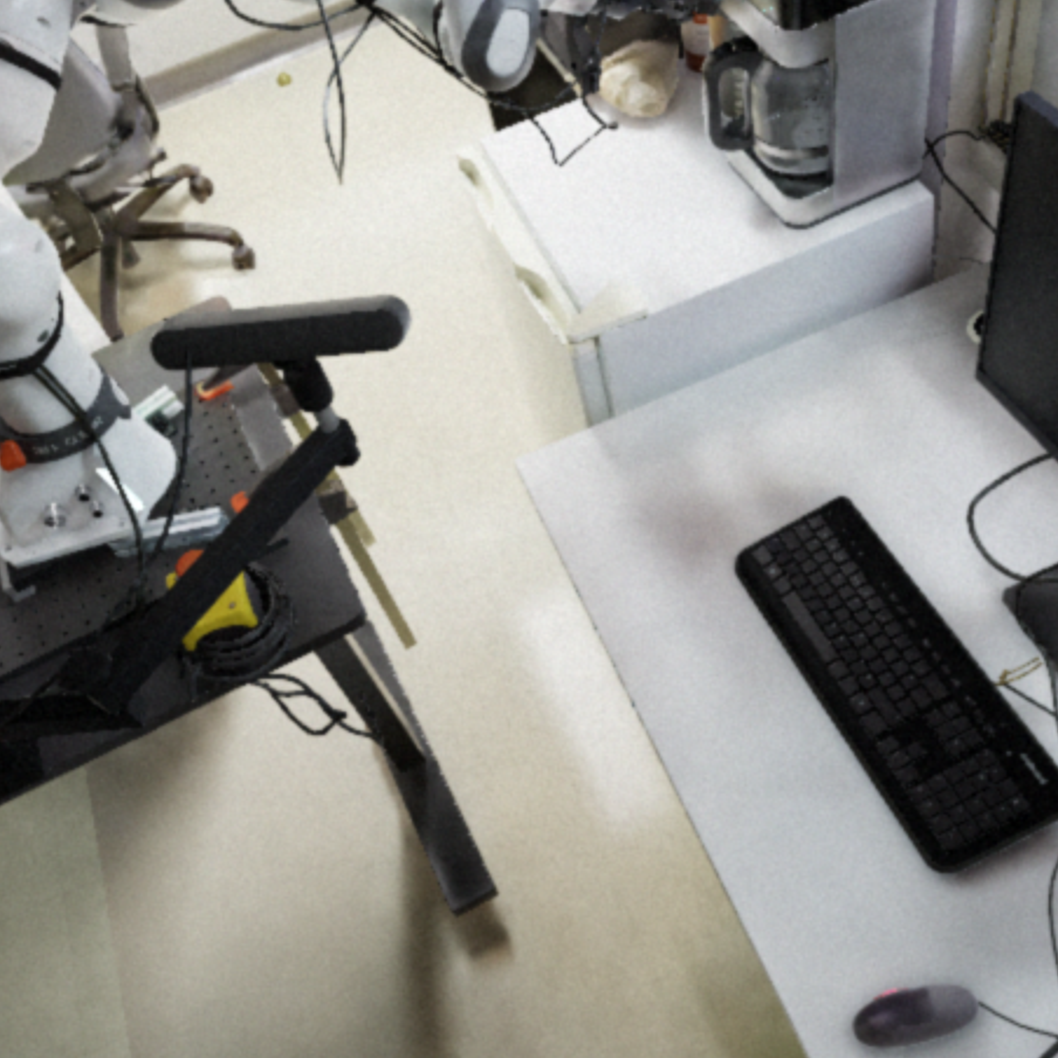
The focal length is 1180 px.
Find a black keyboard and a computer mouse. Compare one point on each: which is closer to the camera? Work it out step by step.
Black keyboard: pixel (949, 764), depth ~ 121.1 cm
Computer mouse: pixel (939, 1017), depth ~ 106.3 cm
Depths: 106.3 < 121.1
Answer: computer mouse
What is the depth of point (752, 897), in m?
1.191
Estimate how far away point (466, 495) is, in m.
2.494
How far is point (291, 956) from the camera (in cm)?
199.4
